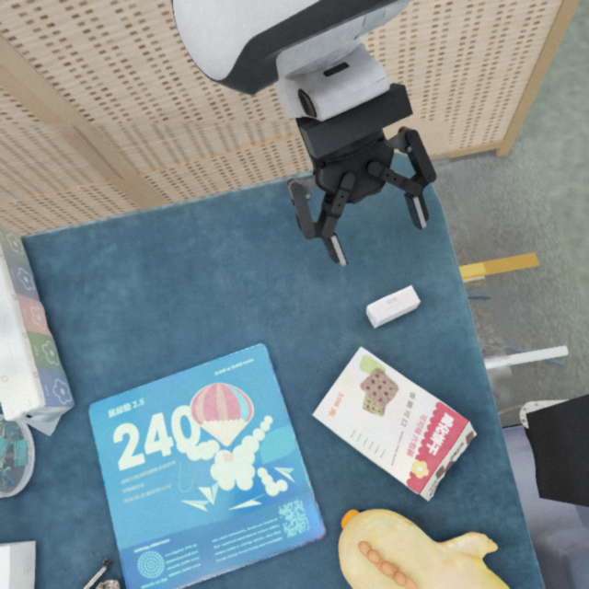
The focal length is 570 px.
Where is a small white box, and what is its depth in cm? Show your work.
Location: (381, 313)
Edges: (369, 318), (416, 294)
Size in the image = sqrt((416 - 369)^2 + (318 - 294)^2) = 53 px
Physical size: about 6.5 cm
Depth = focal length * physical size / size in the image = 570 * 6.5 / 53 = 69.9 cm
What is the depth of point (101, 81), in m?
1.002
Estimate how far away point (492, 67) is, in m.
1.225
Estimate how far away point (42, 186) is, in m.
1.313
